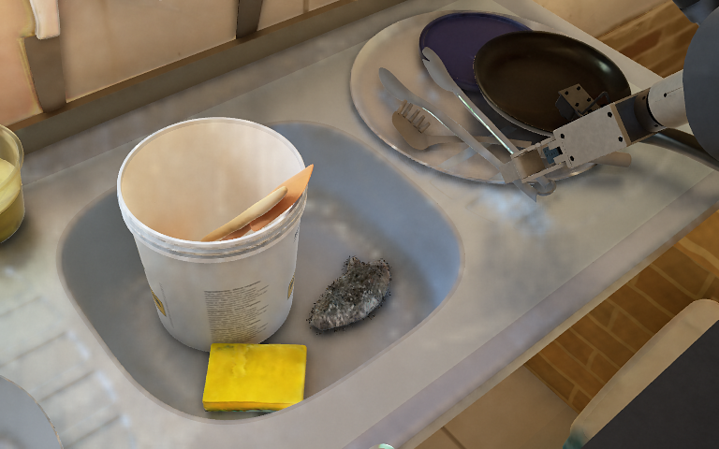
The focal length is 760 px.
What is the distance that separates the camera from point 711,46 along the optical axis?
0.577 feet

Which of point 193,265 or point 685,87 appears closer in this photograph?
point 685,87

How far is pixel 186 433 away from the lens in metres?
0.643

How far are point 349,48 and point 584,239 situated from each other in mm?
430

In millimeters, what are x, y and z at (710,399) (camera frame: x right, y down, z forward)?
(142, 71, 309)

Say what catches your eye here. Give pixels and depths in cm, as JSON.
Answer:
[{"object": "white handled knife", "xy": [46, 45], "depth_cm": 79.0}, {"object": "light tan spatula", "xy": [268, 202], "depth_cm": 71.5}, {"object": "wooden pasta server", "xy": [411, 138], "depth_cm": 91.5}, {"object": "black handled knife", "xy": [249, 25], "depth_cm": 96.2}]

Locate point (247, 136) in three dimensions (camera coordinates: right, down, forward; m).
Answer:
(-0.122, -0.096, 0.829)

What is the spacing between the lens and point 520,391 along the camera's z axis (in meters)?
1.773

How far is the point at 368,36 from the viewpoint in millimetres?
1070

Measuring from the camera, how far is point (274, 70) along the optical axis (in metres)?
0.996

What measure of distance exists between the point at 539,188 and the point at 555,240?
0.082 m

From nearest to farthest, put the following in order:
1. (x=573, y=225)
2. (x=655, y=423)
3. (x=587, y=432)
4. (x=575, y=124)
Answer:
1. (x=655, y=423)
2. (x=575, y=124)
3. (x=573, y=225)
4. (x=587, y=432)

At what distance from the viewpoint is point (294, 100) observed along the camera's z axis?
3.170 ft

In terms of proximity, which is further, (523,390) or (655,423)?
(523,390)

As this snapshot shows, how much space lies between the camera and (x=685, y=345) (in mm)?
1190

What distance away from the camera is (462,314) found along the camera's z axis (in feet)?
2.457

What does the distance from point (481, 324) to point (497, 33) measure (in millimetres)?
504

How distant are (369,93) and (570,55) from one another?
11.18 inches
